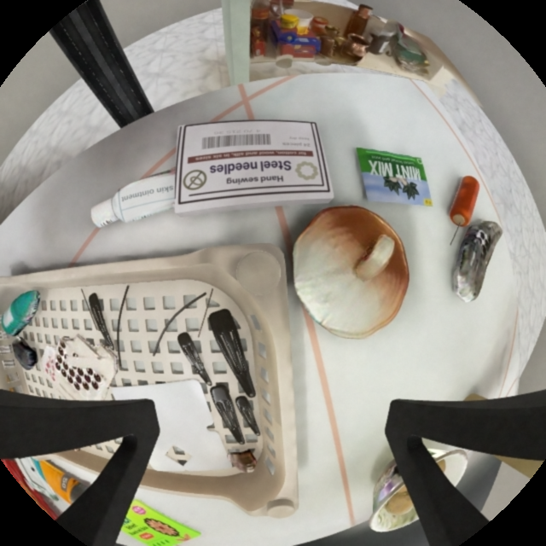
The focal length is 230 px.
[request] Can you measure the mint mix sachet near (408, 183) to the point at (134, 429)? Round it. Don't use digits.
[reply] Twenty-one centimetres.
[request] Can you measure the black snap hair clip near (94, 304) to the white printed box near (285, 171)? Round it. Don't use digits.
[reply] Sixteen centimetres.
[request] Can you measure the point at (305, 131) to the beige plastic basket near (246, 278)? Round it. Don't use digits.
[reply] Eleven centimetres.
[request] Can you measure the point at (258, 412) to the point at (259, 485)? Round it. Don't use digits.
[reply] Six centimetres.
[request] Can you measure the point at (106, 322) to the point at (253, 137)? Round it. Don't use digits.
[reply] Sixteen centimetres.
